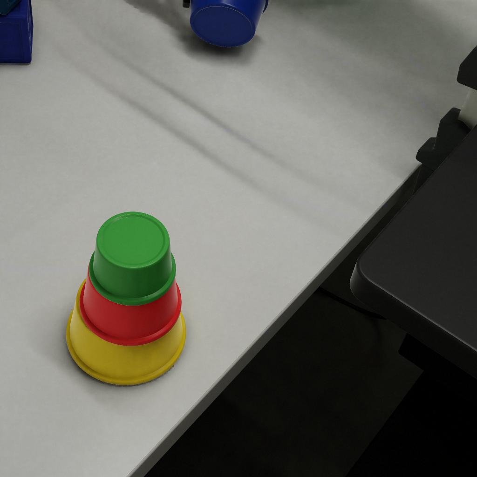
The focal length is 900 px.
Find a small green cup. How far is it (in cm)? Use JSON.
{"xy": [118, 271], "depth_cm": 55.8}
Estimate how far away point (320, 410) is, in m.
1.361
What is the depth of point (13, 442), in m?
0.601
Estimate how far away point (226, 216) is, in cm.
73.9
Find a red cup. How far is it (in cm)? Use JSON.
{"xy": [166, 308], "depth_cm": 60.1}
